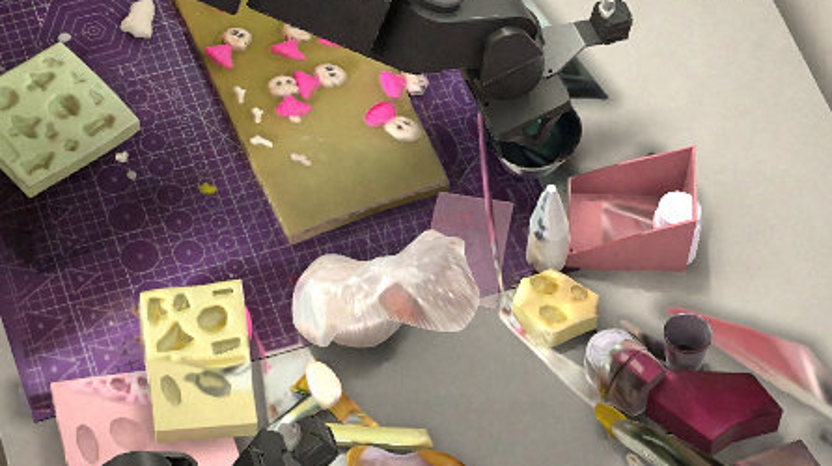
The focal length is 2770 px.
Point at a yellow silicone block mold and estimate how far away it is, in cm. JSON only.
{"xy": [189, 366], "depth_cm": 210.6}
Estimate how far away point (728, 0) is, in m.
2.410
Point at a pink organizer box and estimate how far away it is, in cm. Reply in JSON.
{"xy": [605, 232], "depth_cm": 224.9}
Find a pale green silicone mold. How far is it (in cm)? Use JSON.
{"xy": [45, 129], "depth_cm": 226.4}
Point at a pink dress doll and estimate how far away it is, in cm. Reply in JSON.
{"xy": [392, 127], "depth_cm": 228.2}
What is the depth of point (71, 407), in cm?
210.0
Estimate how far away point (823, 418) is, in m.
2.153
